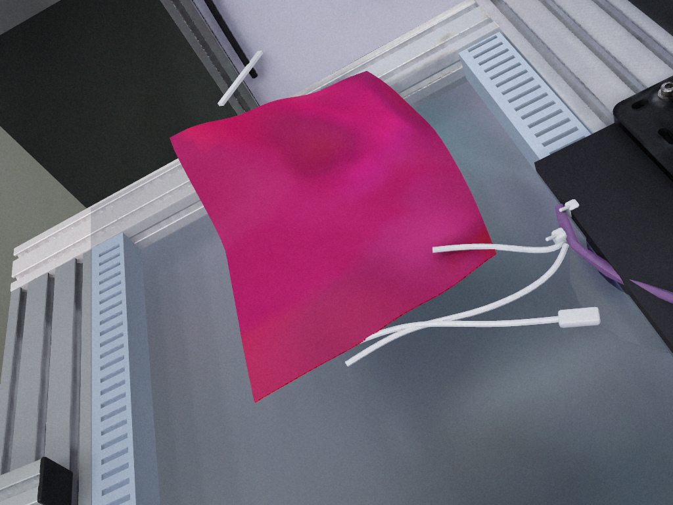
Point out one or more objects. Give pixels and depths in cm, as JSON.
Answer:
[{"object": "pinkish-red rectangular sheet", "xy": [352, 187], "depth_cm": 48.6}]

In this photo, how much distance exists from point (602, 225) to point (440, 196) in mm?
109

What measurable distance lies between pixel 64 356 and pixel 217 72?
0.872ft

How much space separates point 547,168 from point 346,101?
17.6cm

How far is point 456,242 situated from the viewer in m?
0.429

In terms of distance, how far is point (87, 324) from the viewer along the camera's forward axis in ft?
1.788

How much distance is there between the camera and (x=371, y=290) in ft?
1.425

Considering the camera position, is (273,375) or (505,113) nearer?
(273,375)

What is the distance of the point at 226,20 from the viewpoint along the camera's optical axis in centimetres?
55.4

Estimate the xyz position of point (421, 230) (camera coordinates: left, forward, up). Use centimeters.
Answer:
(-5.7, 44.2, 1.5)

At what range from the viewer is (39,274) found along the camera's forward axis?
0.611 m

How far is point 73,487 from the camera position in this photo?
46.1cm

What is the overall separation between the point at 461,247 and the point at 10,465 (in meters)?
0.370

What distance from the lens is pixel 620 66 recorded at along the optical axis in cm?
49.1

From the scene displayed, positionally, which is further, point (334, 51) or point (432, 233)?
point (334, 51)

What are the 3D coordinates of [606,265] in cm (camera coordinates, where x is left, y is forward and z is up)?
(-15.6, 38.4, -0.8)

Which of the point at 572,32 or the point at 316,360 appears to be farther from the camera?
the point at 572,32

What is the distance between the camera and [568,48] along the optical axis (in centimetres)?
51.3
